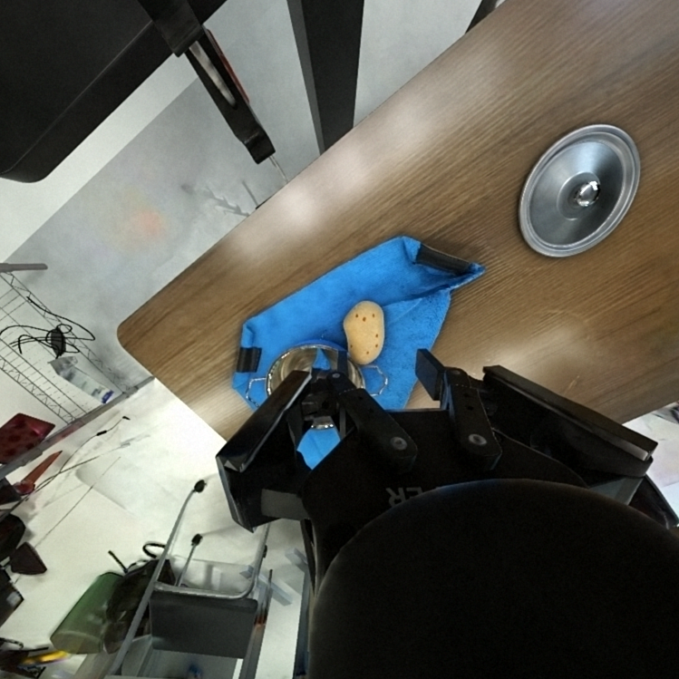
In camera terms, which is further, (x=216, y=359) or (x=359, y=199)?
(x=216, y=359)

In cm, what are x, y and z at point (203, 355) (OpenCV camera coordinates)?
(-15.3, 1.9, 24.8)

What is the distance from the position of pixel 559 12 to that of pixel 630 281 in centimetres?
23.1

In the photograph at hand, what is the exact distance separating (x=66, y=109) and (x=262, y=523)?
23.6 cm

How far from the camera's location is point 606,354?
0.246 meters

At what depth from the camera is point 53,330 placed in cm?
82.2

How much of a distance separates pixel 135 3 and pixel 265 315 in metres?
0.186

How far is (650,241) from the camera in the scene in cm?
20.6

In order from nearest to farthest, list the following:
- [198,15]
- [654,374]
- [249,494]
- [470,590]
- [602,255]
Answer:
1. [470,590]
2. [249,494]
3. [198,15]
4. [602,255]
5. [654,374]

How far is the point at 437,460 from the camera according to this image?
71 millimetres

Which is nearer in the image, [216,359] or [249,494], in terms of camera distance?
[249,494]

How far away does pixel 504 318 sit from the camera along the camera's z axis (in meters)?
0.233

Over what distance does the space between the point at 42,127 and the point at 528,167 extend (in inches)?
13.34

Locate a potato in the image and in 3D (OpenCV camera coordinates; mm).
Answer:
(358, 333), at (17, -5, 196)

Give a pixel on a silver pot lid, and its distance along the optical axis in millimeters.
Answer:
[582,208], 193 millimeters

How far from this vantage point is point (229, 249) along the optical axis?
21.0 cm

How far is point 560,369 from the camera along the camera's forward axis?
9.97 inches

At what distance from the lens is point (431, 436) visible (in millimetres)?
80

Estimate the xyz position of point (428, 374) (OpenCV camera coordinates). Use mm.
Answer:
(58, 24, 143)
